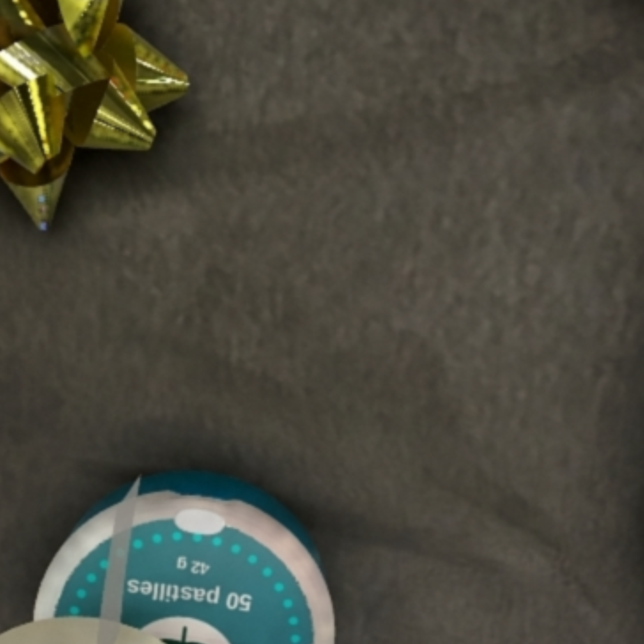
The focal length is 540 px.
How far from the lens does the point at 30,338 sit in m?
0.14

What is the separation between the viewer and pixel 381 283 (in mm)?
150

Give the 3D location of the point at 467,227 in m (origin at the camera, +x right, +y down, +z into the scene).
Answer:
(0.037, -0.023, 0.154)

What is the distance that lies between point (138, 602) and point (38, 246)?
0.10m

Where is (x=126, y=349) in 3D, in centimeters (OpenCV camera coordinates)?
(-5.3, 0.8, 13.9)

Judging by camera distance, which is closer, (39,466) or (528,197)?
(39,466)

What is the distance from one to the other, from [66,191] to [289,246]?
2.29 inches

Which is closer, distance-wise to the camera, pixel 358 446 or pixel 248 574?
pixel 248 574

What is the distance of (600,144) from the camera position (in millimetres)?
156

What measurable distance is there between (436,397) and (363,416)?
0.02m

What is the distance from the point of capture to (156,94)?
0.13m

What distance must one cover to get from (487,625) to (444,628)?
0.01 meters

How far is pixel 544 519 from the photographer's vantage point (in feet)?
0.51

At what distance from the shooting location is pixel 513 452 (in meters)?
0.16

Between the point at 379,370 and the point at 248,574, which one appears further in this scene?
the point at 379,370

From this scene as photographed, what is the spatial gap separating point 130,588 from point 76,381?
56 mm

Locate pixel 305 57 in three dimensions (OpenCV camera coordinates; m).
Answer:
(-0.006, -0.064, 0.147)

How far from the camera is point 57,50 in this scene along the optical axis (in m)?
0.12

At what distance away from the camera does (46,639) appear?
73mm

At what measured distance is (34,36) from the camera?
0.374ft
